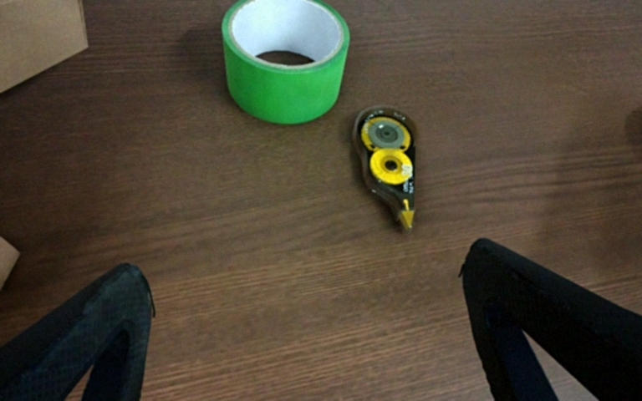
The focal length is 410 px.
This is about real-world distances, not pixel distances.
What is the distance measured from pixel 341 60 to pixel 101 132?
0.175 metres

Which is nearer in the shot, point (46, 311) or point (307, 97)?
point (46, 311)

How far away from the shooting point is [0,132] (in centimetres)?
27.5

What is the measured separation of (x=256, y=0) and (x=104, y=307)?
0.283 meters

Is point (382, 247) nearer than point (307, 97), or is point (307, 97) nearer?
point (382, 247)

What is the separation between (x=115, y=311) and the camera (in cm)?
7.7

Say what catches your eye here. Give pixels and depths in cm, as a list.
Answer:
- green tape roll (300, 24): 32.6 cm

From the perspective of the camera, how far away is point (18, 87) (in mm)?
297

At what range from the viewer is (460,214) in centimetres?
28.4

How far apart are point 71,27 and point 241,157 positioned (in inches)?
4.93

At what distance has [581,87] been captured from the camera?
0.371 m

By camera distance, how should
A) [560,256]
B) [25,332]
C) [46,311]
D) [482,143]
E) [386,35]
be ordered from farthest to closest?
[386,35]
[482,143]
[560,256]
[46,311]
[25,332]

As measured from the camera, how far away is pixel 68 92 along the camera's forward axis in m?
0.300

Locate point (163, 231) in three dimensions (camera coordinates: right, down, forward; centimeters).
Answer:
(-9.7, 1.9, 25.2)

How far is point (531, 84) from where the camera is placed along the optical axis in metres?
0.365

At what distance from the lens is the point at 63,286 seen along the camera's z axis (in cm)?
22.8

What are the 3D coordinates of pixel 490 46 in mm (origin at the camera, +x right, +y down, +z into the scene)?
(160, -146, 387)

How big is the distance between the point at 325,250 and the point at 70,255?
0.150m
